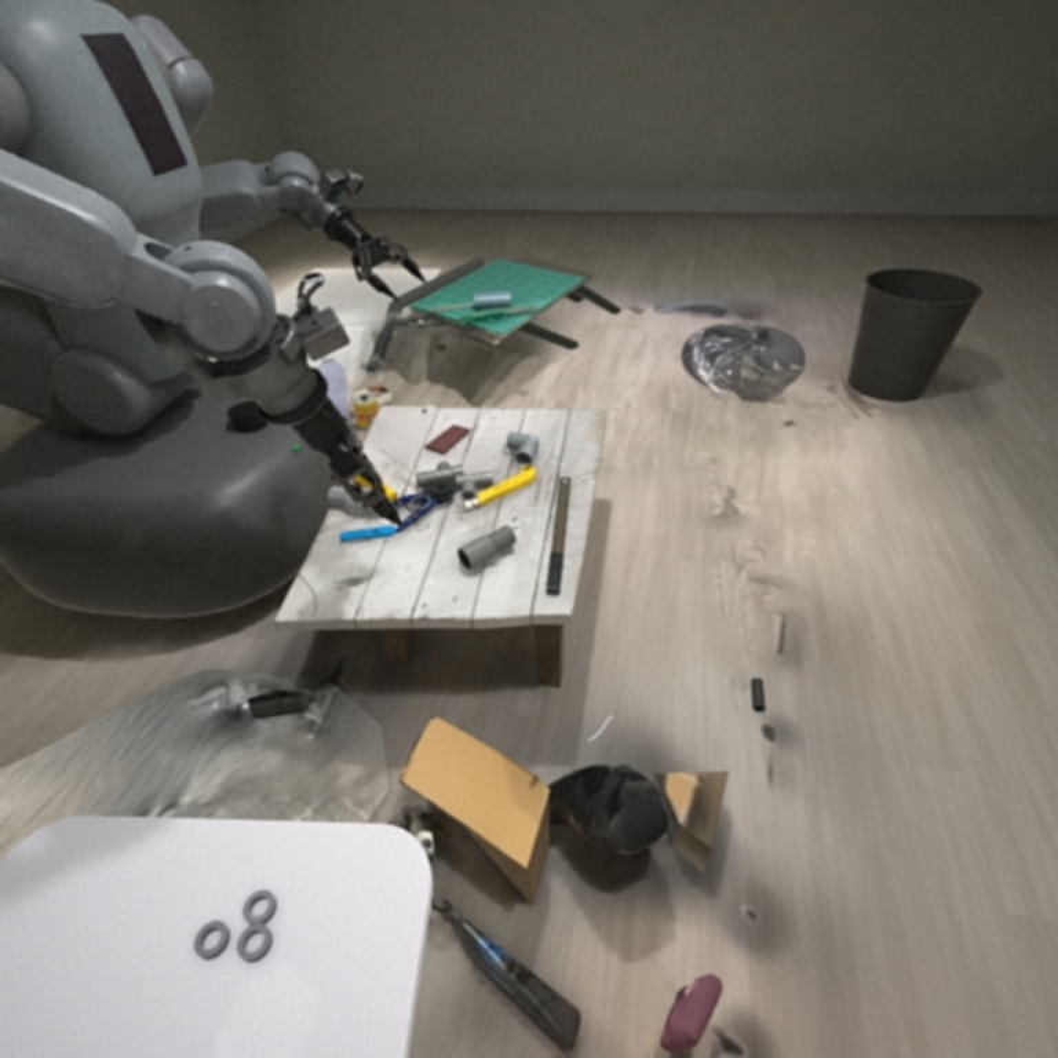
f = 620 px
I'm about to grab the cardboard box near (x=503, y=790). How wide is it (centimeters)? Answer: 8.7 cm
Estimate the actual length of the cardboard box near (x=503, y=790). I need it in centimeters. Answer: 20.3 cm
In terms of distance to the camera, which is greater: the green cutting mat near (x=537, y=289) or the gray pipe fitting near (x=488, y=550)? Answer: The green cutting mat
